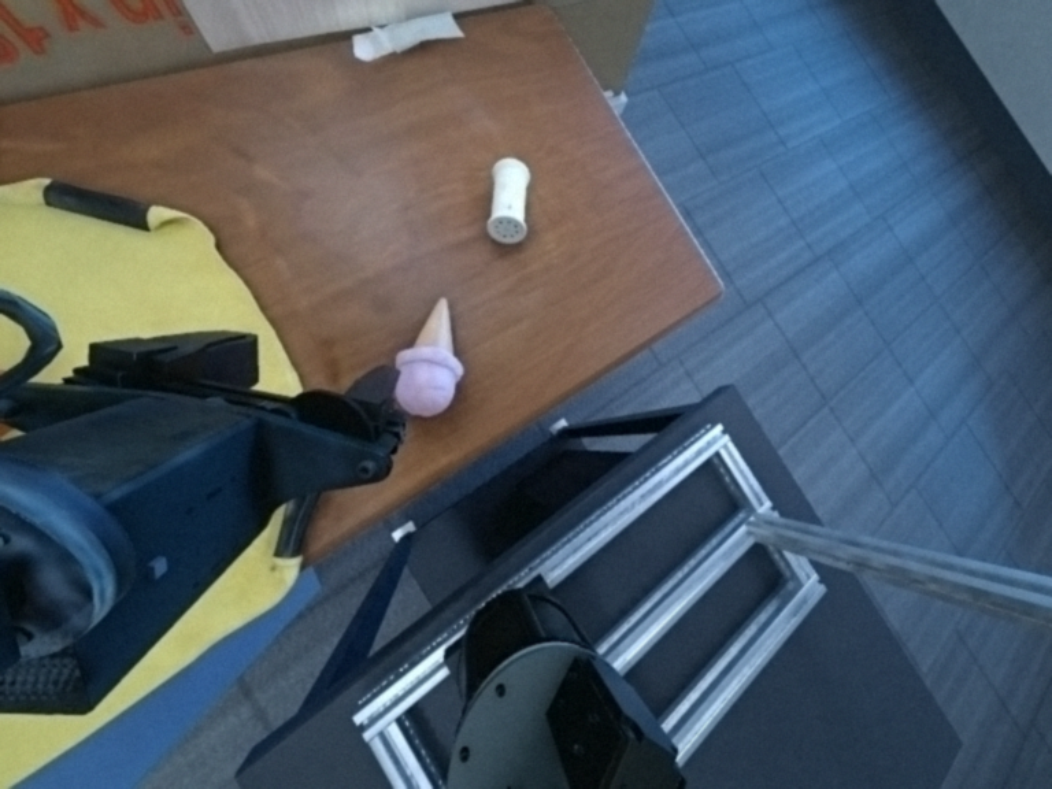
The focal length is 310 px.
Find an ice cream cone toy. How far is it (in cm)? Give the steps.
Location: (432, 395)
Edge pixels: (396, 356), (454, 356)
Span in the image = 454 − 396 = 58 px
Real span ≈ 3.5 cm
Distance from the camera = focal length × real span ÷ span in the image = 310 × 3.5 ÷ 58 = 18.7 cm
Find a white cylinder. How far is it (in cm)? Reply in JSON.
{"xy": [504, 170], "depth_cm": 23.0}
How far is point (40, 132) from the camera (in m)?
0.189
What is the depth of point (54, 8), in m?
0.173
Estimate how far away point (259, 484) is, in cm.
9.4
